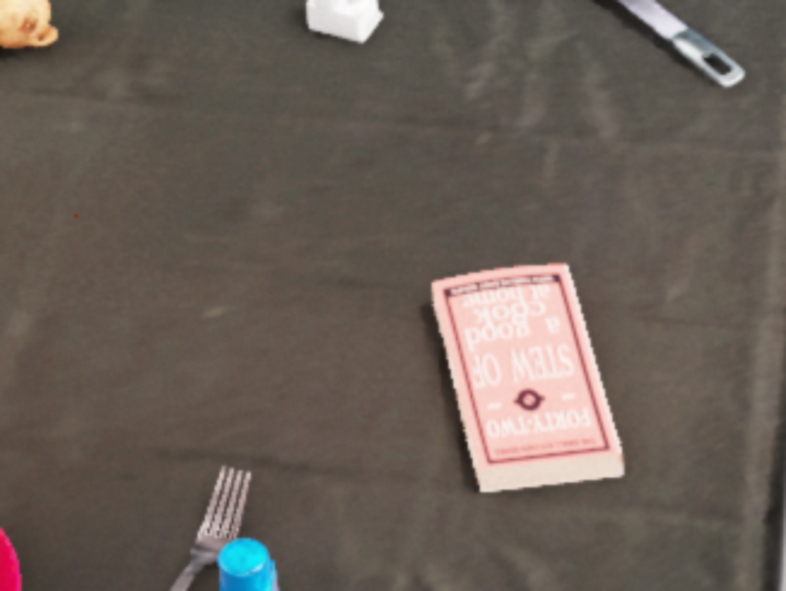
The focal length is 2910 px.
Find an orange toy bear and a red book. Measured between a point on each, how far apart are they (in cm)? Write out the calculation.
Orange toy bear: pixel (18, 1), depth ~ 218.7 cm
Red book: pixel (560, 406), depth ~ 181.9 cm
Offset across the image ~ 45.0 cm
Depth offset = 218.7 - 181.9 = 36.8 cm
Distance = sqrt(offset across the image**2 + depth offset**2) = sqrt(45.0**2 + 36.8**2) = 58.1 cm
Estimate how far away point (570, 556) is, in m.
1.75
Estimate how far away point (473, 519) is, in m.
1.78
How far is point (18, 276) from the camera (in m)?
2.00
